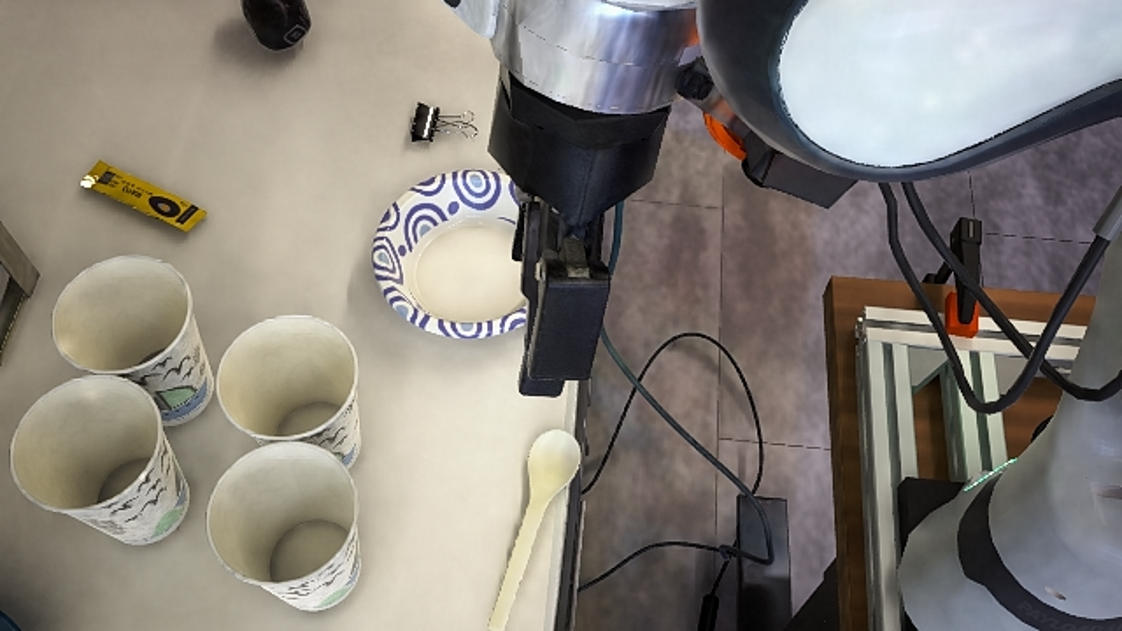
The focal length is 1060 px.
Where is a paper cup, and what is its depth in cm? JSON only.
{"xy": [300, 521], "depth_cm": 71.9}
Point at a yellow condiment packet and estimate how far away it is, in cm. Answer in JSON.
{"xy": [132, 188], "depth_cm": 85.5}
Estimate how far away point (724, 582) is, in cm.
158.9
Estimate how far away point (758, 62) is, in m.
0.273
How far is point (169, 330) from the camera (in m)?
0.768
